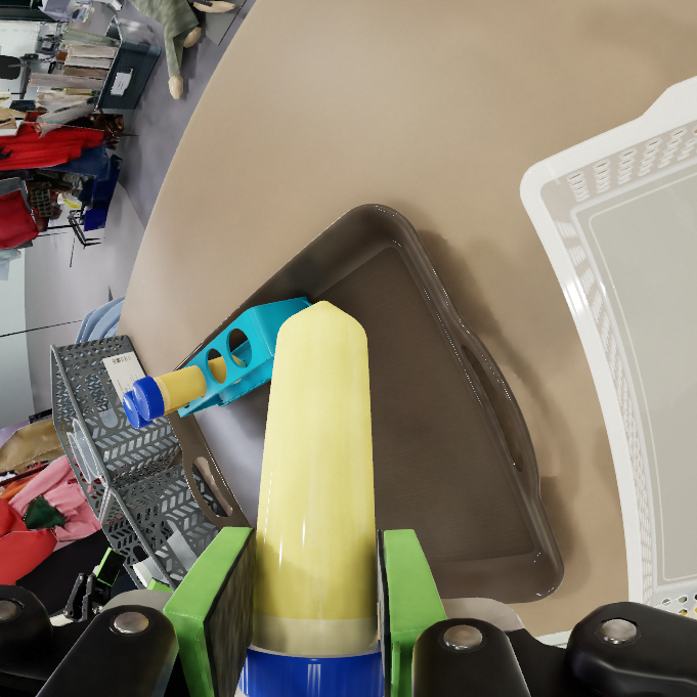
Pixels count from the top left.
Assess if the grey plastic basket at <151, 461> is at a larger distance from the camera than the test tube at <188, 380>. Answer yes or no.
Yes
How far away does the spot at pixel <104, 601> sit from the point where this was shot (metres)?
Approx. 0.292 m
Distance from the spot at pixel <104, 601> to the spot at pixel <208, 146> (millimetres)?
Approx. 480 mm
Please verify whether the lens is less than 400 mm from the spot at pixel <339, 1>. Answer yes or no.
Yes
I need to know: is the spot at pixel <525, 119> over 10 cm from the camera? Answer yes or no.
Yes
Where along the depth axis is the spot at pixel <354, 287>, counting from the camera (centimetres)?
Approx. 26.7 cm
